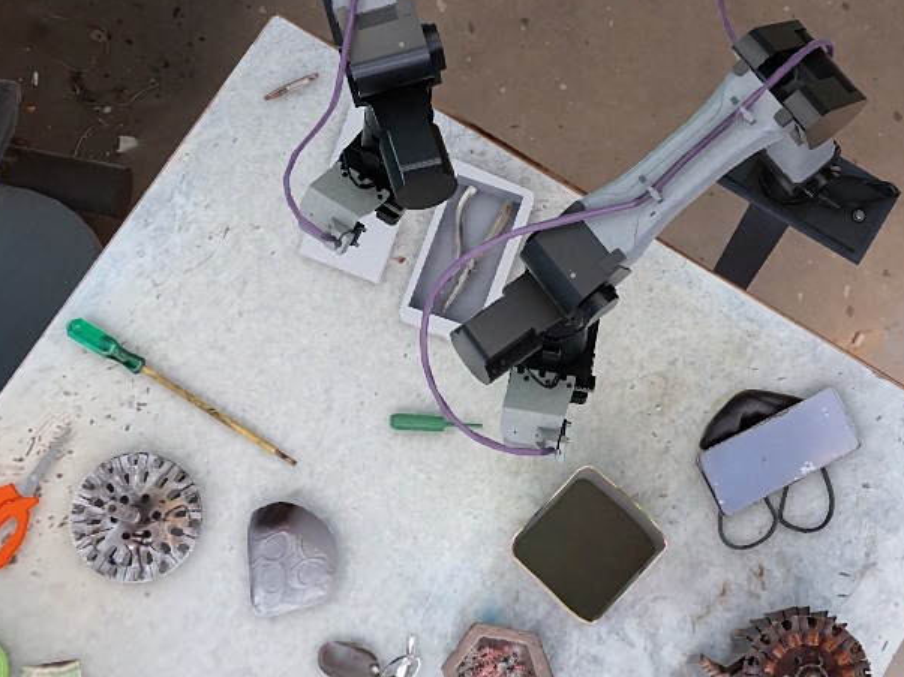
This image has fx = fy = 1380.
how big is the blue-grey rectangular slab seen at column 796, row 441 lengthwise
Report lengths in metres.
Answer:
~0.17 m
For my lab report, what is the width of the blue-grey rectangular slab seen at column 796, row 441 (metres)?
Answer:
~0.07 m
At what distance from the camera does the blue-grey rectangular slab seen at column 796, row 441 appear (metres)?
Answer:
~1.46 m
